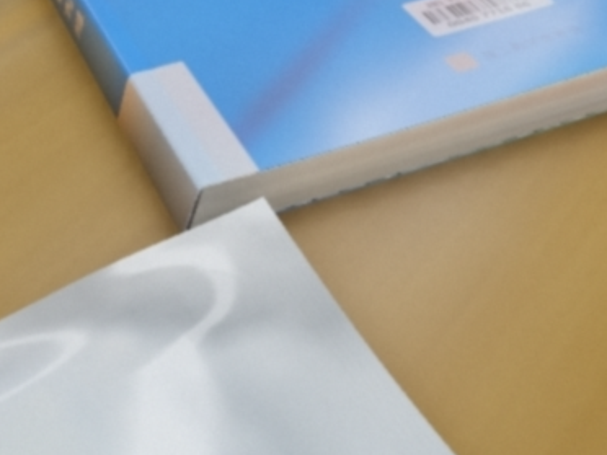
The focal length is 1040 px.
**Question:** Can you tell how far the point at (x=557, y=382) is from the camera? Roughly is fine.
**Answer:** 22 cm

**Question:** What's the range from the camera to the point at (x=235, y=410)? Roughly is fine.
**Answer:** 20 cm

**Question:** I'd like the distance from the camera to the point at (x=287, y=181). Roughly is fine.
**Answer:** 25 cm

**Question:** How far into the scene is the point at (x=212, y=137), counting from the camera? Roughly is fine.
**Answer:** 25 cm

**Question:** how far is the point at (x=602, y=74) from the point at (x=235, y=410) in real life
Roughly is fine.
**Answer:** 14 cm

